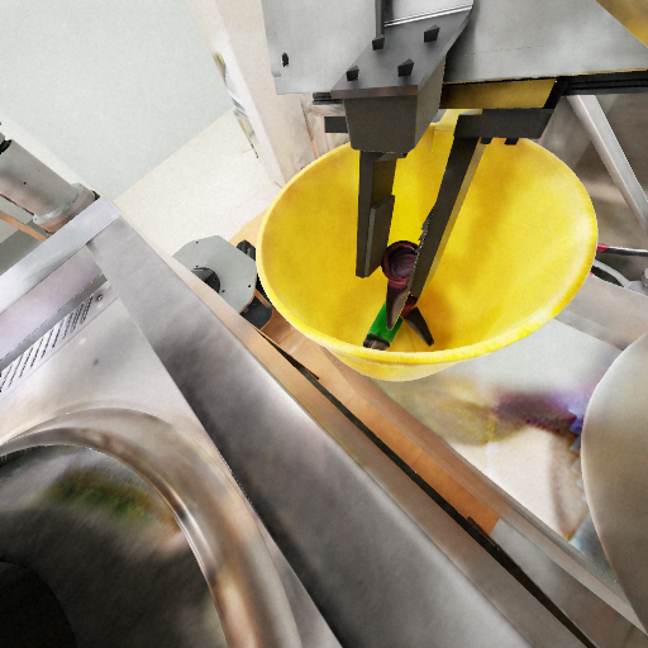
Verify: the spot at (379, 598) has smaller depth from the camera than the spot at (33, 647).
yes
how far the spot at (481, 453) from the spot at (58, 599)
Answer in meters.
0.279 m
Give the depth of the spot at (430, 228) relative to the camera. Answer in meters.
0.112 m
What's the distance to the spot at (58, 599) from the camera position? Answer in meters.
0.128 m
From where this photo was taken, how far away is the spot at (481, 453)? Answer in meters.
0.170 m
